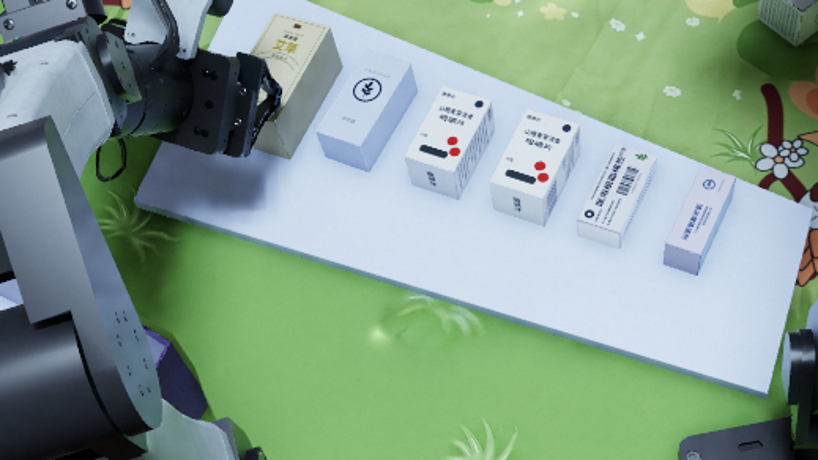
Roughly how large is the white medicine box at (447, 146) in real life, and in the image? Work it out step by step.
True size ≈ 7.7 cm
Edge pixels: (425, 189), (474, 96)
Size in pixels = √((474 - 425)² + (189 - 96)²) = 105 px
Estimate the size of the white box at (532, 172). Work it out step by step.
True size ≈ 7.6 cm
Edge pixels: (511, 215), (559, 118)
Size in pixels = √((559 - 511)² + (215 - 118)²) = 108 px
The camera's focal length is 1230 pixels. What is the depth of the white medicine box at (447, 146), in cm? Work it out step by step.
Distance = focal length · true size / size in pixels = 1230 · 7.7 / 105 = 90.2 cm
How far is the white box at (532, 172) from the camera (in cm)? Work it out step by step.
Distance = focal length · true size / size in pixels = 1230 · 7.6 / 108 = 86.6 cm
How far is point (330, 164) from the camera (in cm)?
94.9
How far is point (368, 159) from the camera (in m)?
0.927
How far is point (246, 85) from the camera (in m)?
0.819
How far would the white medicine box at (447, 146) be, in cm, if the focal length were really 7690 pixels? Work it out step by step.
Distance = focal length · true size / size in pixels = 7690 · 7.7 / 105 = 563.9 cm
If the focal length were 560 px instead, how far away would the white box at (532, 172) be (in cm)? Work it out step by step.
Distance = focal length · true size / size in pixels = 560 · 7.6 / 108 = 39.4 cm
